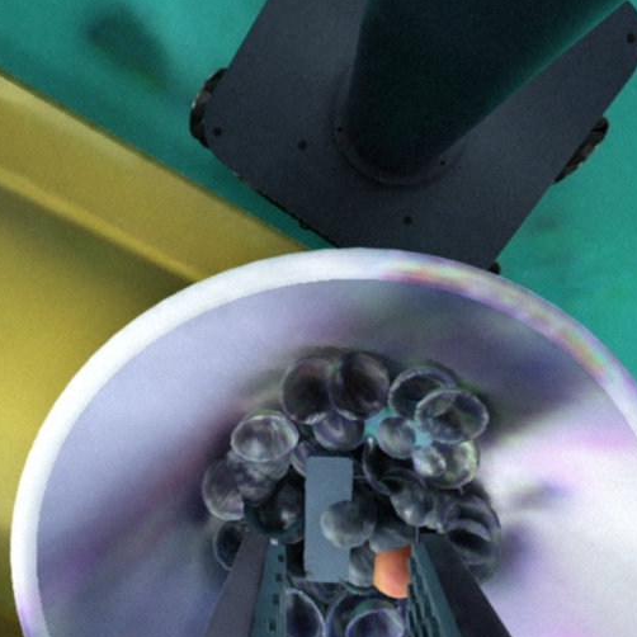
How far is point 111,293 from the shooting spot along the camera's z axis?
0.348 feet

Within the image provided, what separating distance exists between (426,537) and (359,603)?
5.1cm

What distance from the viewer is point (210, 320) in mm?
65

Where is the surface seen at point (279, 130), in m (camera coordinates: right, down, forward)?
(-0.055, -0.271, 0.540)

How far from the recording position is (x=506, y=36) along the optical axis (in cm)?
20.7

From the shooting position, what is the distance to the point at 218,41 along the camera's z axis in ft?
2.53

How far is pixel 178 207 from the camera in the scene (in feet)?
0.34

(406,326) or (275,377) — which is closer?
(406,326)

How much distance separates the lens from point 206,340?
0.07 meters

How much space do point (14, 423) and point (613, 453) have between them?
0.495ft

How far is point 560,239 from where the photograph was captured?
0.84 metres

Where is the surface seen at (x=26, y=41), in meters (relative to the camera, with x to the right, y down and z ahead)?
(-0.599, -0.568, 0.770)

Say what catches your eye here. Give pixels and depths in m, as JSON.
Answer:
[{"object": "grey blue key", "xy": [322, 473], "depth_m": 0.092}]

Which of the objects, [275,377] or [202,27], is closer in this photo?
[275,377]

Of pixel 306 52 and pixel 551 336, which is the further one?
pixel 306 52

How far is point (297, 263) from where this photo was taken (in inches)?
2.33

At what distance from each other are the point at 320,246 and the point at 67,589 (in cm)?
79.4

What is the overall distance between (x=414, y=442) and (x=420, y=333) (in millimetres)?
31
